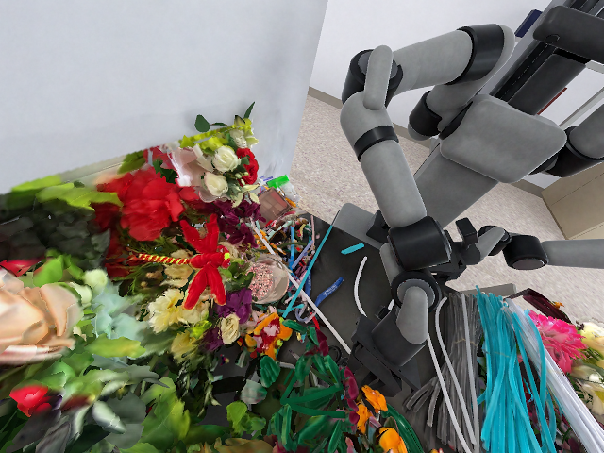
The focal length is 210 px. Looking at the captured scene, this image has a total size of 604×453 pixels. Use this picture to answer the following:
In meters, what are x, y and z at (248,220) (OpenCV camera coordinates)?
(-0.117, -0.013, 0.458)

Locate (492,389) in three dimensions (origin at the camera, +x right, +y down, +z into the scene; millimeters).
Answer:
(318, 272, 350)

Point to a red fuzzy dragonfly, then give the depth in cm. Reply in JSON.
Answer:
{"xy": [207, 274], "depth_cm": 27.5}

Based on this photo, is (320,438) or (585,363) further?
(585,363)

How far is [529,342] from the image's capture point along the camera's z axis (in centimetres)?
36.3

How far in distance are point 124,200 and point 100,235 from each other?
54 mm

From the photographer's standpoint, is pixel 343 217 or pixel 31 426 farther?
pixel 343 217

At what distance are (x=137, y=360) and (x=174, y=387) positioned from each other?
0.06m

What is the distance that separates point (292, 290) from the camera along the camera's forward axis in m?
0.43

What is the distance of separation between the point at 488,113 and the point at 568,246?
311 mm

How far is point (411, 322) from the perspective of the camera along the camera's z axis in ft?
0.86

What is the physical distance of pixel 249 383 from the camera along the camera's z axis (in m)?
0.26

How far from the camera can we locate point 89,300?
19.2 cm

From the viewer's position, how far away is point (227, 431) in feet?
0.70

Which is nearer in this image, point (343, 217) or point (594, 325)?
point (594, 325)

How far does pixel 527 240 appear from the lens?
449 mm

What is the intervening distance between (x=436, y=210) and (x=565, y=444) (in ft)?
1.71

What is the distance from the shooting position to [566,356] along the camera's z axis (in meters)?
0.36
